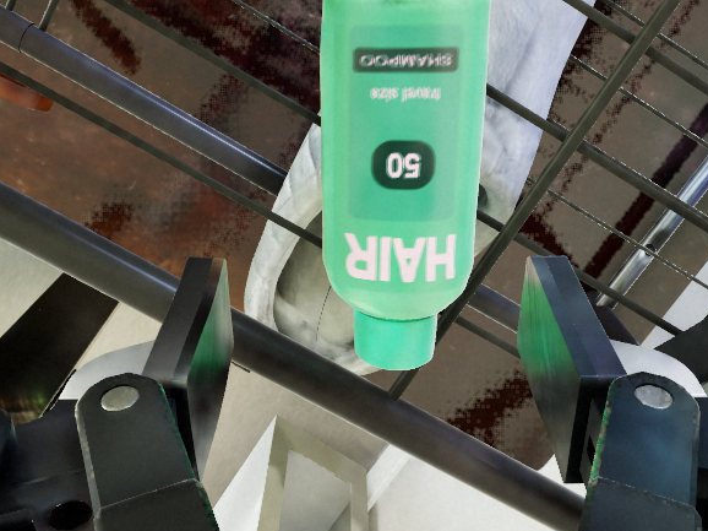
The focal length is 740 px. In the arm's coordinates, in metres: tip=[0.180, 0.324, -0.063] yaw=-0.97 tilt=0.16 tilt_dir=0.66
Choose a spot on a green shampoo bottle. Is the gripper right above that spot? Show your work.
Green shampoo bottle: pixel (384, 166)
Spot straight below the gripper: (373, 235)
Gap right in the image ~ 0.002 m
Gap up in the image ~ 0.018 m
Image right, in the arm's axes = (cos(yaw), sin(yaw)) = (cos(-0.97), sin(-0.97)) = (0.565, -0.825)
Image up, in the arm's axes = (-sin(yaw), cos(yaw)) = (0.825, 0.565)
Move = gap right * image right + gap up * image up = 0.002 * (0.565, -0.825) + 0.018 * (0.825, 0.565) = (0.016, 0.009) m
Target = tip + move = (0.180, 0.324) + (0.016, 0.009) = (0.196, 0.333) m
Length of the move = sqrt(0.016**2 + 0.009**2) = 0.018 m
Lined up (within 0.02 m)? 0.018 < 0.02, so yes
